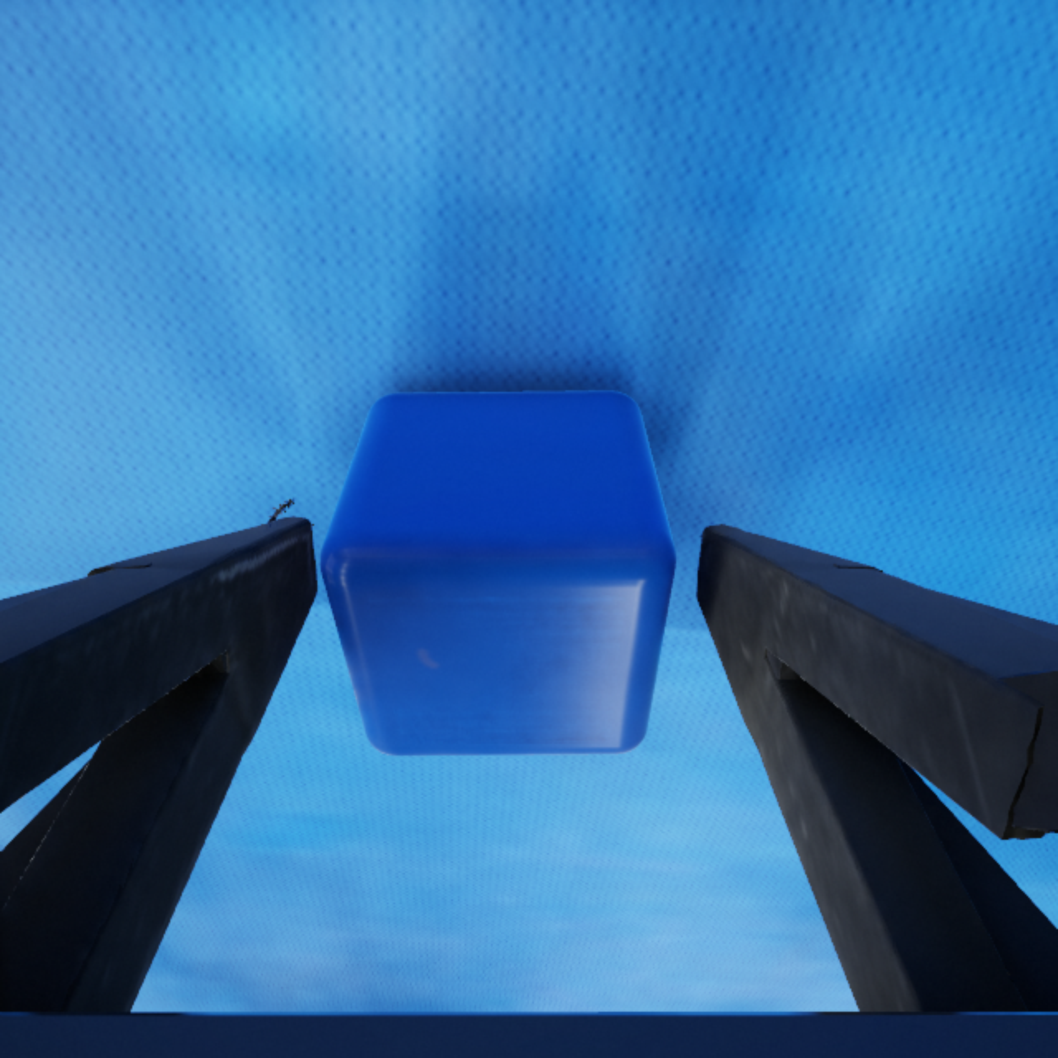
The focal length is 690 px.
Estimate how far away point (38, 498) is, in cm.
11.8
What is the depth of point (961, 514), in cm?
12.1
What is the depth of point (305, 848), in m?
0.20
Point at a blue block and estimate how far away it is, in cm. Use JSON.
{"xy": [519, 531], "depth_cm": 7.7}
